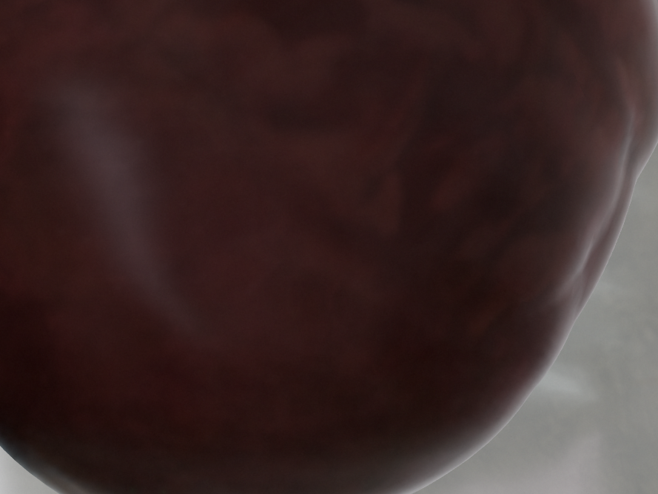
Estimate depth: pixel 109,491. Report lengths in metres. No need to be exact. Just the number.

0.07

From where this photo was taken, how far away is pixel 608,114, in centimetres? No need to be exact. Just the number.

7

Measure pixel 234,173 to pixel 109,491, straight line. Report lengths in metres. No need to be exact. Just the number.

0.03

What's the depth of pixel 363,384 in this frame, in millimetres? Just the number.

63

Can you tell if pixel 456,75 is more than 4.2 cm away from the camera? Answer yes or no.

yes

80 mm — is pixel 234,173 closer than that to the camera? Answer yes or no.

yes

